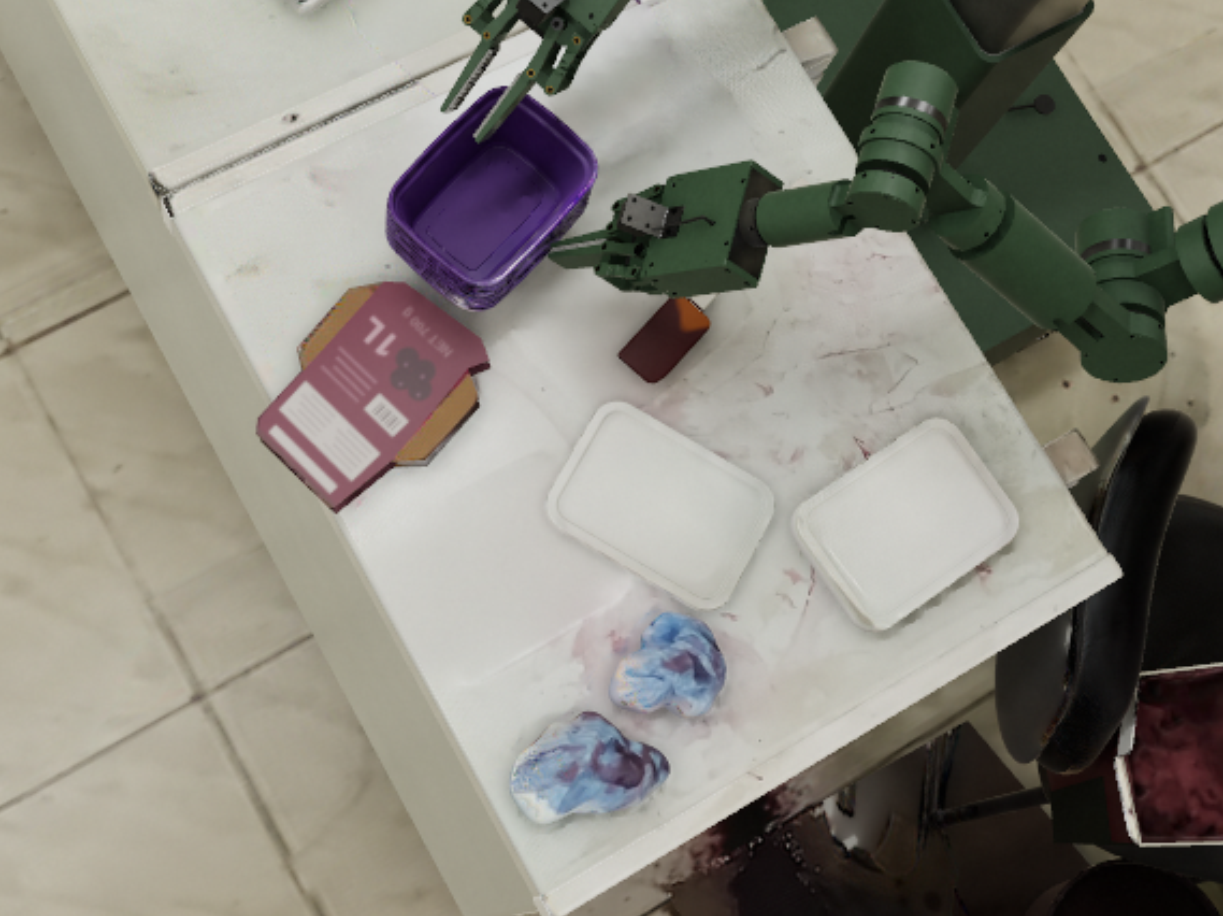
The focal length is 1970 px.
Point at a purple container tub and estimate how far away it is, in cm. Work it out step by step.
Location: (493, 188)
Endpoints: (441, 133), (546, 238)
Size in the image = sqrt((546 - 441)**2 + (238 - 133)**2) = 148 px
Actual size ~ 12.8 cm
Distance from the camera = focal length * actual size / size in the image = 1970 * 12.8 / 148 = 170.4 cm
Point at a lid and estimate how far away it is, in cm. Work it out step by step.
Location: (914, 534)
Endpoints: (863, 462), (950, 584)
Size in the image = sqrt((950 - 863)**2 + (584 - 462)**2) = 150 px
Actual size ~ 13.0 cm
Distance from the camera = focal length * actual size / size in the image = 1970 * 13.0 / 150 = 170.7 cm
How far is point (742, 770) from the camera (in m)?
1.674
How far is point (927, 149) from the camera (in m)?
1.417
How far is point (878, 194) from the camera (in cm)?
140.3
